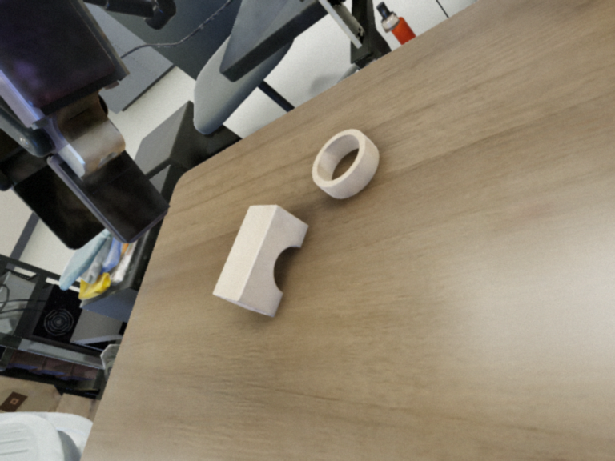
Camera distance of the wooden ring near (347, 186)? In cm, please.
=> 24.5cm
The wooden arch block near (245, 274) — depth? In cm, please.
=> 24.1cm
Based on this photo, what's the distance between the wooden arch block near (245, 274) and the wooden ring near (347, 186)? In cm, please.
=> 7.7cm
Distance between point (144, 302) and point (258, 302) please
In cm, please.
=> 18.8cm
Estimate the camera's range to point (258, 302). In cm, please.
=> 24.3cm
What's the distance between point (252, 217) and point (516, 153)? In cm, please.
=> 15.0cm
